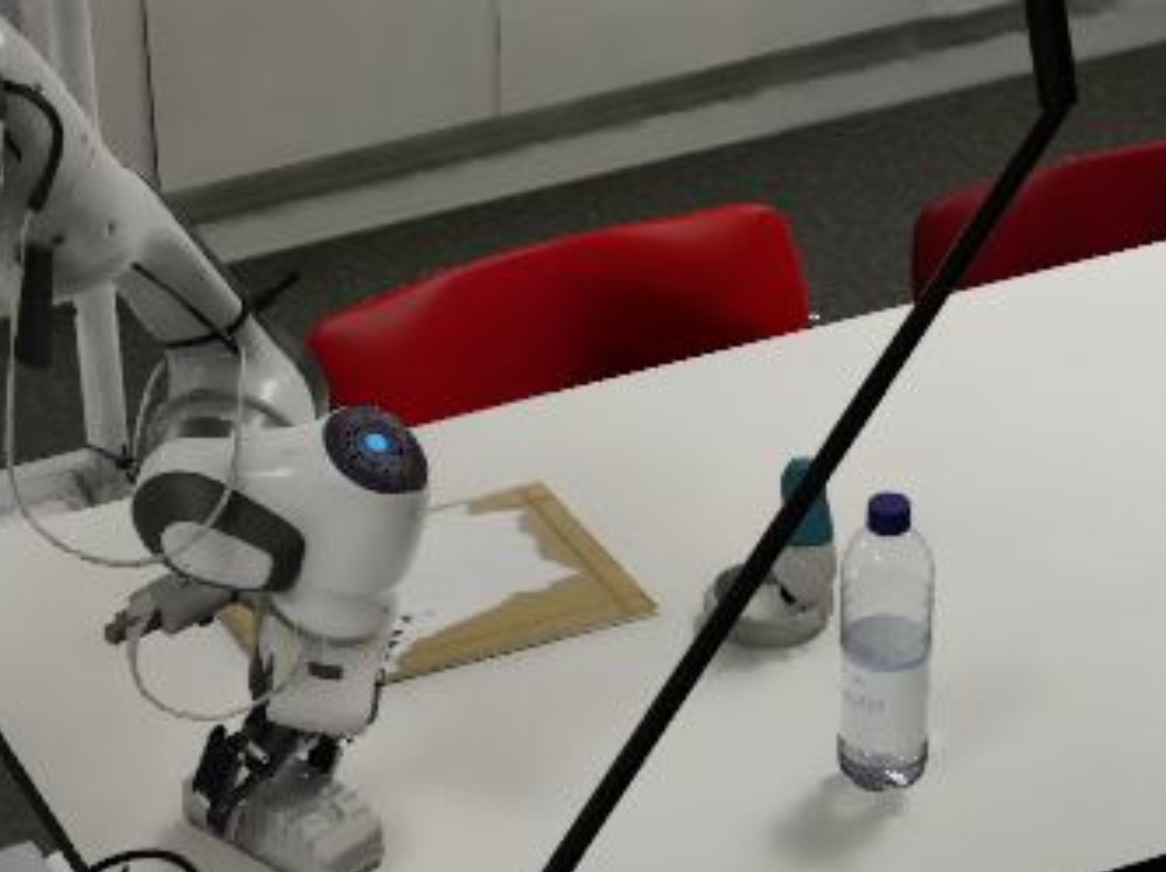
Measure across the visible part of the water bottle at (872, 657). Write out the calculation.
Physical size ≈ 6.0 cm
Opposite edges: (840, 656), (930, 659)
Apparent size = √((930 - 840)² + (659 - 656)²) = 90 px
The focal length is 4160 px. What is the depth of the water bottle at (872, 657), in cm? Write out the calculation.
Depth = focal length × physical size / apparent size = 4160 × 6.0 / 90 = 277.3 cm
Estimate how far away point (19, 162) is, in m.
2.376
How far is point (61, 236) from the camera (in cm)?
240.5
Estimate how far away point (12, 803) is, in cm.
413.4
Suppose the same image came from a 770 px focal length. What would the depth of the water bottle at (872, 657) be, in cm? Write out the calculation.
Depth = focal length × physical size / apparent size = 770 × 6.0 / 90 = 51.3 cm
